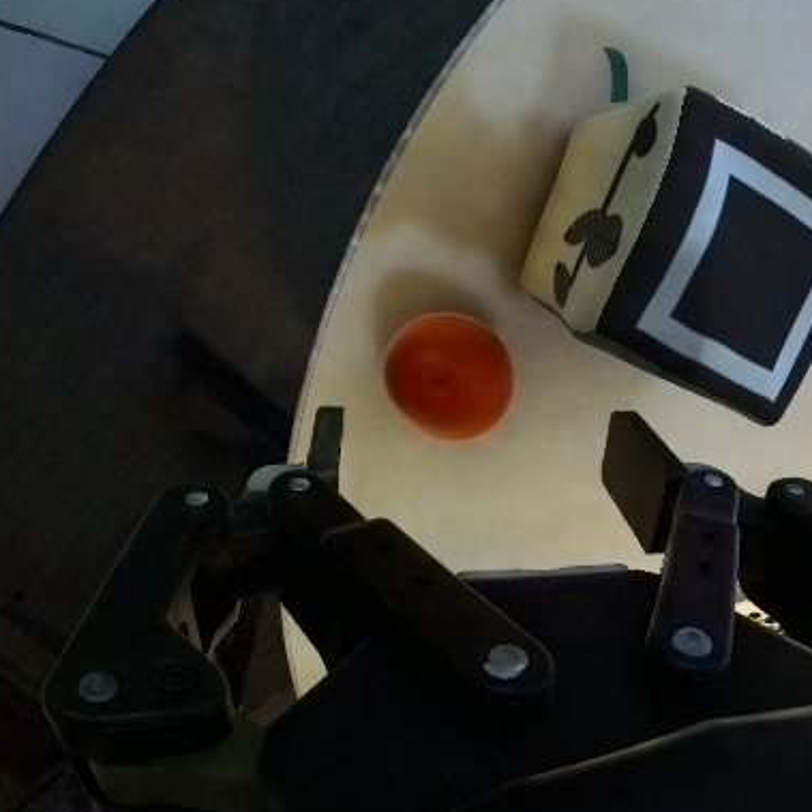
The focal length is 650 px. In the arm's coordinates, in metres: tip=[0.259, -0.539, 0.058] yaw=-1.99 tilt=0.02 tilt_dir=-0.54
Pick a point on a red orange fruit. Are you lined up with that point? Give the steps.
Red orange fruit: at (453, 382)
Where the gripper would land: (462, 397)
Offset right in the picture ≈ -0.003 m
Offset up in the picture ≈ 0.005 m
Picture right, in the arm's axes = (cos(yaw), sin(yaw)) = (cos(-1.99), sin(-1.99)) = (-0.407, -0.913)
Picture up, in the arm's axes = (-sin(yaw), cos(yaw)) = (0.913, -0.407)
Move = offset right × picture right + offset up × picture up = -0.003 × (-0.407, -0.913) + 0.005 × (0.913, -0.407) = (0.006, 0.001) m
Target = tip + move = (0.259, -0.539) + (0.006, 0.001) = (0.265, -0.538) m
Length of the move = √(0.006² + 0.001²) = 0.006 m
Lined up (within 0.02 m)? 0.006 < 0.02, so yes
